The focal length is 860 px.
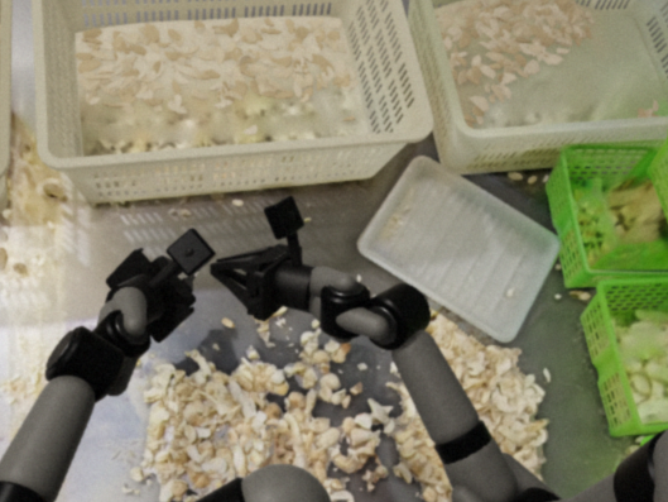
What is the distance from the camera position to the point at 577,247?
1.240 metres

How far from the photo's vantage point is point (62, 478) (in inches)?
31.58

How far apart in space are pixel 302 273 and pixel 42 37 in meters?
0.475

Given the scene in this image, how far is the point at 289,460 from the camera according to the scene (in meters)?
1.129

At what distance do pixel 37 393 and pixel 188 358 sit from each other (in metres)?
0.200

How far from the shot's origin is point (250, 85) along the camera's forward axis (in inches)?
51.34

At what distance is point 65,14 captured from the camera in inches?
50.91

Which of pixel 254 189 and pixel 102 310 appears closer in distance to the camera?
pixel 102 310

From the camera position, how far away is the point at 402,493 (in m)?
1.151

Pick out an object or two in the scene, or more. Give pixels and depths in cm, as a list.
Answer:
- clear plastic tray [464, 254]: 130.6 cm

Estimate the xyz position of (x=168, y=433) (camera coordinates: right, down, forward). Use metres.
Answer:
(-0.216, 0.237, 1.126)

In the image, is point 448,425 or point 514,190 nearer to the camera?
point 448,425

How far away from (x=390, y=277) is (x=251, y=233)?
0.710 feet

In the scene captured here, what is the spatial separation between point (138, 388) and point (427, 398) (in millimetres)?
409

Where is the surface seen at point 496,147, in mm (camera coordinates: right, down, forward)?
(240, -153, 1255)

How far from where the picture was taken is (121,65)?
128.8 centimetres

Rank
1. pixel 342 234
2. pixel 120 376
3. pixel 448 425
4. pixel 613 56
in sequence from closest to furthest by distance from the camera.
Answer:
pixel 120 376, pixel 448 425, pixel 342 234, pixel 613 56

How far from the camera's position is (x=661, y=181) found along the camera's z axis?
1286 millimetres
